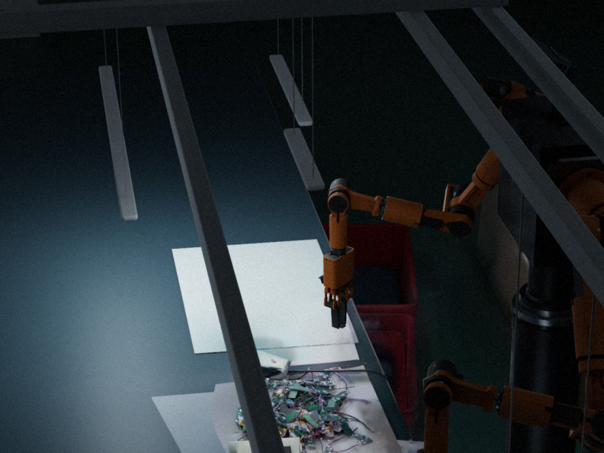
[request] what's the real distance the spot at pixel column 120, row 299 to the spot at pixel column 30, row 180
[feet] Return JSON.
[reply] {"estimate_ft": 2.9}
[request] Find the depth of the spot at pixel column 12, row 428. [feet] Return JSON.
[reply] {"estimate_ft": 12.3}
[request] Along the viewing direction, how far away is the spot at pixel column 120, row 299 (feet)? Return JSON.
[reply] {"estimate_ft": 14.1}
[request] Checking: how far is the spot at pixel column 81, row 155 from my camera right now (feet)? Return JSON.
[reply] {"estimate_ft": 17.1}
